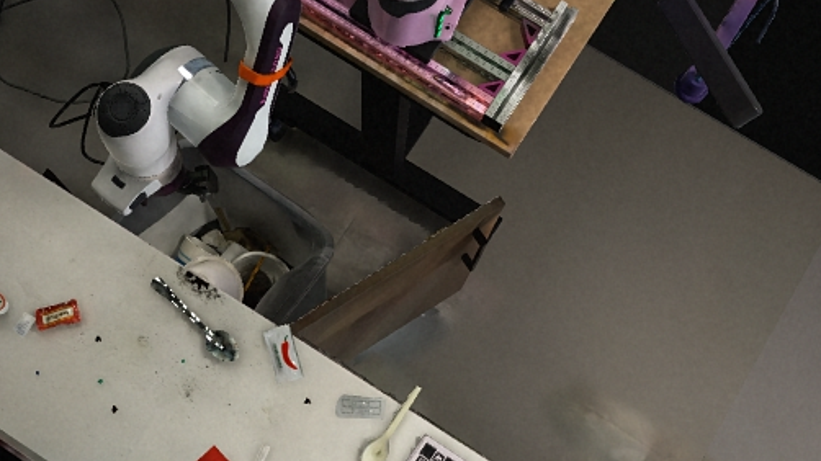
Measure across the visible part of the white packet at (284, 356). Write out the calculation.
Real span ≈ 8.8 cm
Edge pixels: (276, 326), (291, 380)
Span in the image = sqrt((291 - 276)^2 + (380 - 326)^2) = 56 px
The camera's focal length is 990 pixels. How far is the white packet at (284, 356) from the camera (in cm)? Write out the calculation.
Depth = focal length * real span / span in the image = 990 * 8.8 / 56 = 155.6 cm
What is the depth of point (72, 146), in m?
2.532
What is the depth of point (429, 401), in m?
2.416
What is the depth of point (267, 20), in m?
1.160
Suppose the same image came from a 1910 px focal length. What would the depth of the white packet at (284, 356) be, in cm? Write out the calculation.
Depth = focal length * real span / span in the image = 1910 * 8.8 / 56 = 300.1 cm
